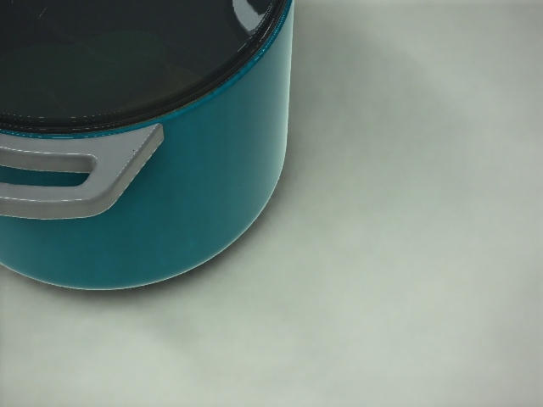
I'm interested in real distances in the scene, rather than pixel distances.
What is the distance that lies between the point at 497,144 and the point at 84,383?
151 mm

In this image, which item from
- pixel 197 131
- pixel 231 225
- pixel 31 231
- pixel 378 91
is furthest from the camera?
pixel 378 91

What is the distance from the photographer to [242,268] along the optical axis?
362 mm

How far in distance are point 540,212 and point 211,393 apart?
117 millimetres

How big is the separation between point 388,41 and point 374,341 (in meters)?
0.116

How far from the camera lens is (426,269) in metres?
0.361

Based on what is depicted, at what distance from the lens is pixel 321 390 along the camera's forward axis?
339 millimetres

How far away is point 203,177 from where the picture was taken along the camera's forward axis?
31.8 centimetres

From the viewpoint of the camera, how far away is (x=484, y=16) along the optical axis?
0.420 metres

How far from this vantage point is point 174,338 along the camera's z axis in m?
0.348

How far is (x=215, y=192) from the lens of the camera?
0.328 meters

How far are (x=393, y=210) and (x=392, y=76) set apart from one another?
5.4 centimetres

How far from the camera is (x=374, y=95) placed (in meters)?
0.400

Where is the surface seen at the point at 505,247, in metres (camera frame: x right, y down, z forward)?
(0.071, 0.013, 0.365)

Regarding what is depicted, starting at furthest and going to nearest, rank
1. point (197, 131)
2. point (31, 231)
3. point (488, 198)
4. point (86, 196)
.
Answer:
1. point (488, 198)
2. point (31, 231)
3. point (197, 131)
4. point (86, 196)

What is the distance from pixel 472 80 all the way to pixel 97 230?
0.147m

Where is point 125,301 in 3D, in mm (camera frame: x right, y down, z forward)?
(-43, 29, 356)

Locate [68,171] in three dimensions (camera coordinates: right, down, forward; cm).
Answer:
(-4.9, -0.8, 29.0)

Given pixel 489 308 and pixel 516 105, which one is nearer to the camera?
pixel 489 308

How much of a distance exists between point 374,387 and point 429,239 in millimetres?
53

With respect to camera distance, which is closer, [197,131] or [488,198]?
[197,131]

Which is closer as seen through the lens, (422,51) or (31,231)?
(31,231)

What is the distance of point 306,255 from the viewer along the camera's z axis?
364 mm
